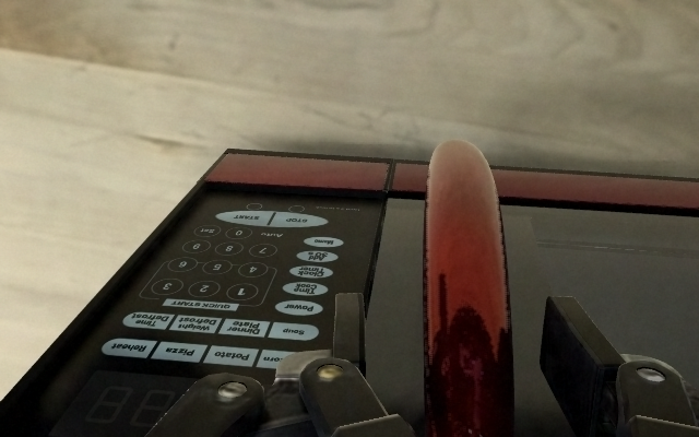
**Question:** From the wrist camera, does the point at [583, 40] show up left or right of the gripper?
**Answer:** right

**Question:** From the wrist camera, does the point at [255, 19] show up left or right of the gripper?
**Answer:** left

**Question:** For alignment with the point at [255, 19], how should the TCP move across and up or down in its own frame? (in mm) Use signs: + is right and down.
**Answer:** (-81, -78)

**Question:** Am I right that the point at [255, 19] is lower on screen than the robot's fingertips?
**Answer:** no

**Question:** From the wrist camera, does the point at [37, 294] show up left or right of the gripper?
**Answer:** left

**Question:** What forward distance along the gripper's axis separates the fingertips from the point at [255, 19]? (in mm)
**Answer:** 230

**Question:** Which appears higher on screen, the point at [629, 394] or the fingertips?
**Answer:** the fingertips

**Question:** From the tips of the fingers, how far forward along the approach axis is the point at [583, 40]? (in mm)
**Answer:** 206

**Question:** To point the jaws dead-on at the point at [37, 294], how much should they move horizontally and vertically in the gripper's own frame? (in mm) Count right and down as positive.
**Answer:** (-259, 119)

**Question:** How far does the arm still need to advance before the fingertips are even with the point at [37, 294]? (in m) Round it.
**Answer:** 0.28

